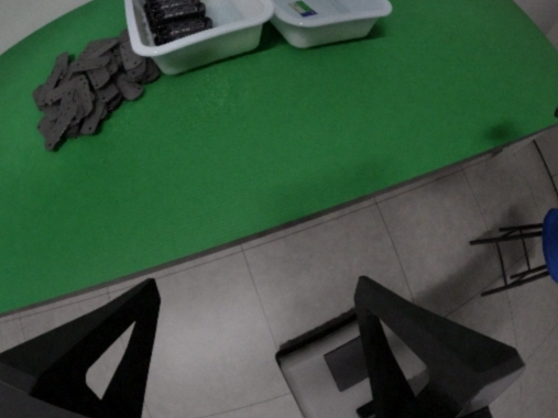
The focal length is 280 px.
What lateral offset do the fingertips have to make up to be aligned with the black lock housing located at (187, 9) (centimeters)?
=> That's 10.7 cm left.
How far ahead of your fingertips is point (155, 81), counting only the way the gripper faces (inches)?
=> Estimated 13.6 in.
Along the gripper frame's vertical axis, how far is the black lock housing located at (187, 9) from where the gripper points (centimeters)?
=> Move 20.9 cm up.
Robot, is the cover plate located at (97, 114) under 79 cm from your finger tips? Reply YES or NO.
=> YES
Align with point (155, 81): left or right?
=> From what I can see, left.
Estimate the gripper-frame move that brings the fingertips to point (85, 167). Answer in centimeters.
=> The gripper should go 24.6 cm left, 1.6 cm down and 24.7 cm forward.
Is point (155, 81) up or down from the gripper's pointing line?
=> Move up.
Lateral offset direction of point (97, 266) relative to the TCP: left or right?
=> Left.
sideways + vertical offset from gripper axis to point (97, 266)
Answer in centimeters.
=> It's 20.1 cm left and 11.7 cm down.
